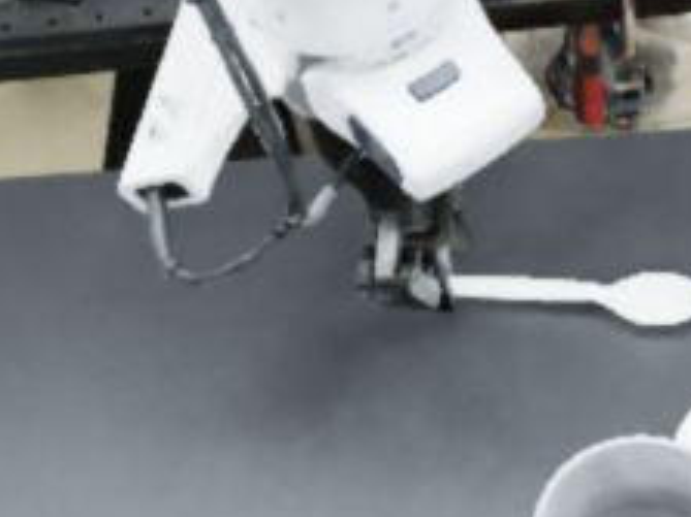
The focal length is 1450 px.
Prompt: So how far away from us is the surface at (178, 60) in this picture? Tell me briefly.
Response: Estimated at 0.647 m.

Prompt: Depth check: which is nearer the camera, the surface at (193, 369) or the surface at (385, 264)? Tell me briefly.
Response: That would be the surface at (385, 264).

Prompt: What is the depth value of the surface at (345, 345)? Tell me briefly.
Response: That's 0.772 m.

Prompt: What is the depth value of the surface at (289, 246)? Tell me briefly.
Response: About 0.814 m from the camera.

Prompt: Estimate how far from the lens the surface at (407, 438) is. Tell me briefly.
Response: The depth is 0.735 m.

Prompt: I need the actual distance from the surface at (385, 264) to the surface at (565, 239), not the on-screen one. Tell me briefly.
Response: My estimate is 0.161 m.

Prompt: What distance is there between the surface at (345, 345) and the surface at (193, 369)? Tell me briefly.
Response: Roughly 0.082 m.

